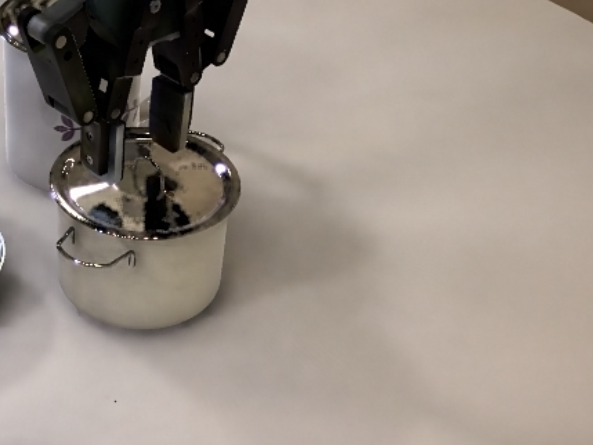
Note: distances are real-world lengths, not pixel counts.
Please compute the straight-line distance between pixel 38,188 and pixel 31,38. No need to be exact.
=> 0.20m
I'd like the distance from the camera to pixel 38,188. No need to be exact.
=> 0.69m
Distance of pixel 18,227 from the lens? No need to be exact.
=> 0.66m
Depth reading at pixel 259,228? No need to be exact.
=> 0.69m
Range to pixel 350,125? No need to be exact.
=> 0.79m
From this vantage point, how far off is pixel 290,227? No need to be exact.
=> 0.69m
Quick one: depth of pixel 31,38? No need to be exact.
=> 0.50m
